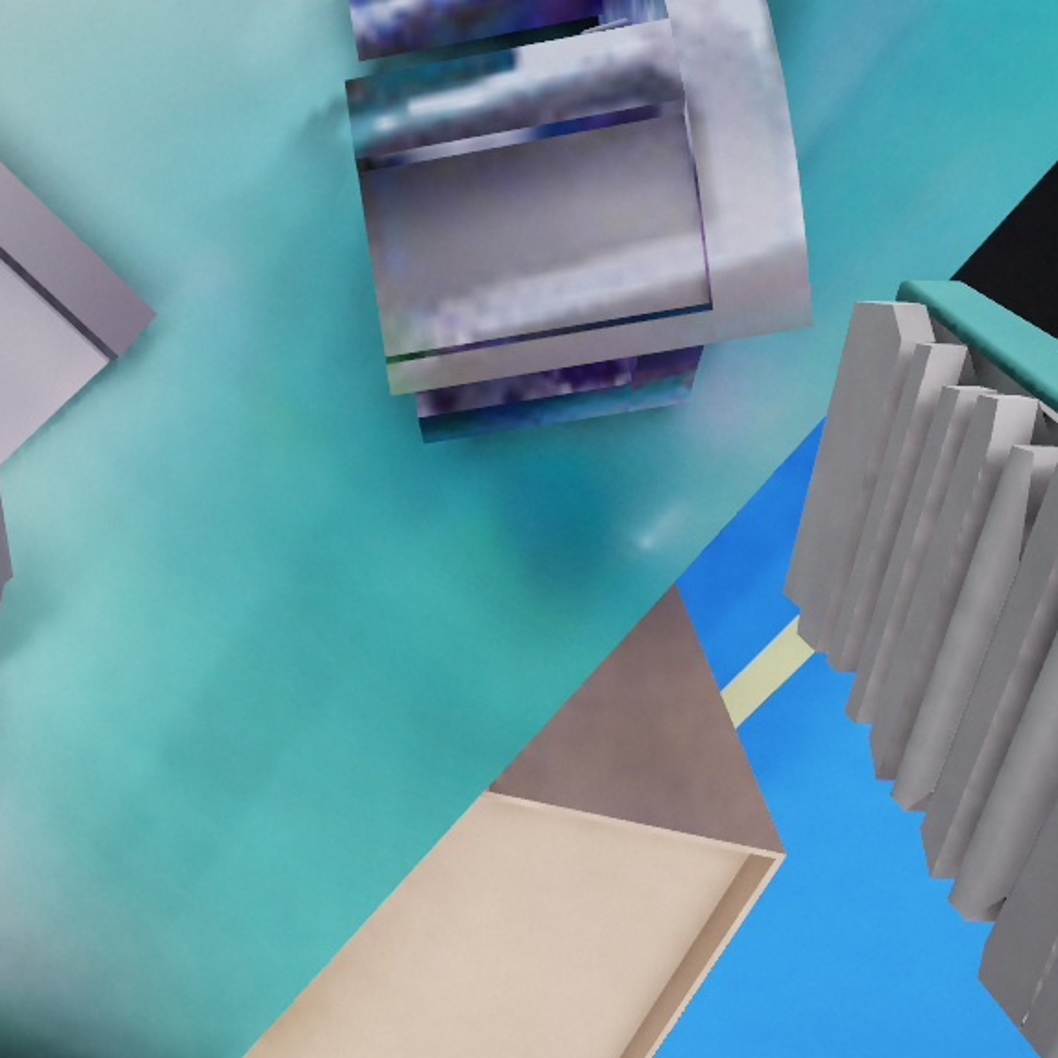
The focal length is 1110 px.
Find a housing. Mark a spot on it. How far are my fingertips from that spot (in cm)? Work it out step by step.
Where the fingertips would meet: pixel (412, 440), depth ≈ 7.9 cm
Housing: pixel (656, 213), depth ≈ 10.5 cm
Forward = object depth − fingertip depth = 10.5 − 7.9 = 2.6 cm
Right of the fingertips ≈ 2.4 cm
Down from the fingertips ≈ -2.5 cm
Total distance = √(forward² + right² + down²) = √(2.6² + 2.4² + (-2.5)²) = 4.3 cm
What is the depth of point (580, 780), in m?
0.703
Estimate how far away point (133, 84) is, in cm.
14.8
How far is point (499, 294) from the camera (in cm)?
10.7
